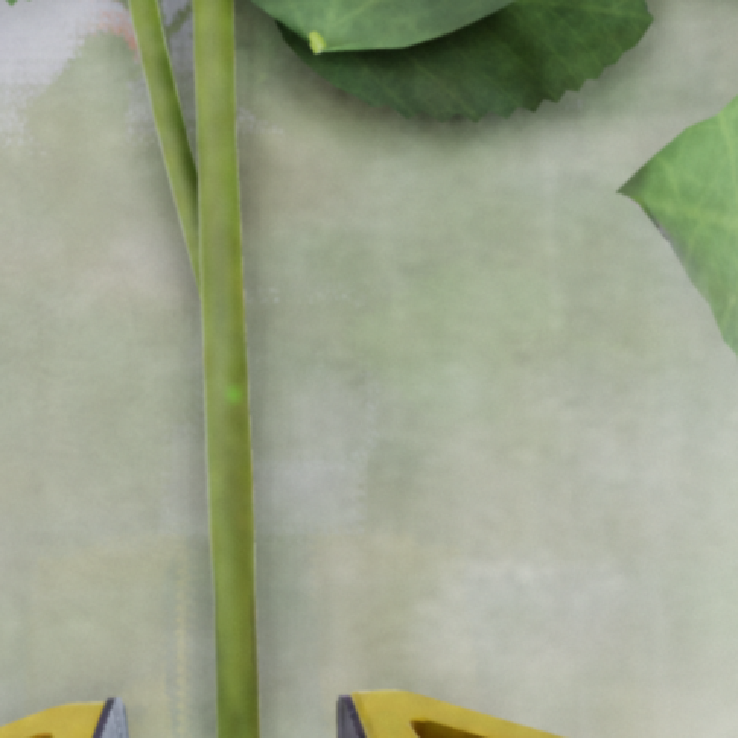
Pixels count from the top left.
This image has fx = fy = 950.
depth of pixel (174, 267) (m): 0.115
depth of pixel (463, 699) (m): 0.119
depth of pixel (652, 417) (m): 0.122
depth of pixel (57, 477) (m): 0.113
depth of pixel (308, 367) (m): 0.117
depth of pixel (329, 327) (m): 0.118
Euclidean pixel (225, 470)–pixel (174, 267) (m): 0.033
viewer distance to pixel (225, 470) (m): 0.094
